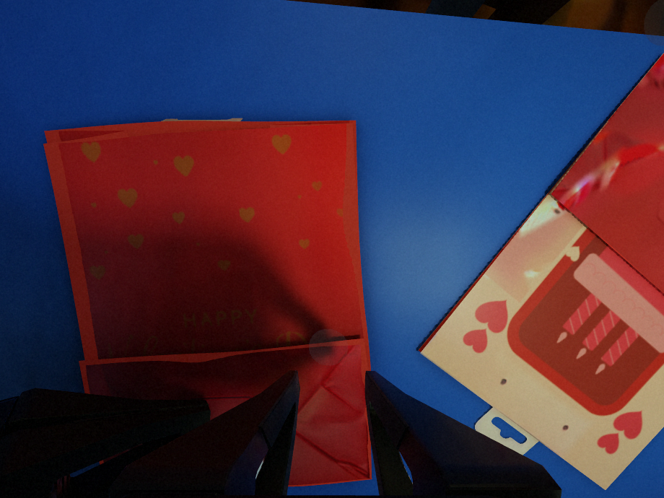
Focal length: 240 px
The estimated depth of the surface at column 588, row 411 from the camera is 17.9 centimetres.
The clear round sticker seen at column 338, row 338 lies at roughly 14.4 centimetres from the camera.
The estimated depth of the surface at column 356, row 150 from the camera is 14.6 centimetres.
The distance between the lens and the surface at column 513, row 171 is 15.3 centimetres.
The segment joining the surface at column 630, row 315 and the clear round sticker seen at column 338, row 338 has a length of 20.6 centimetres.
Measured from the camera, the surface at column 630, row 315 is 17.0 centimetres away.
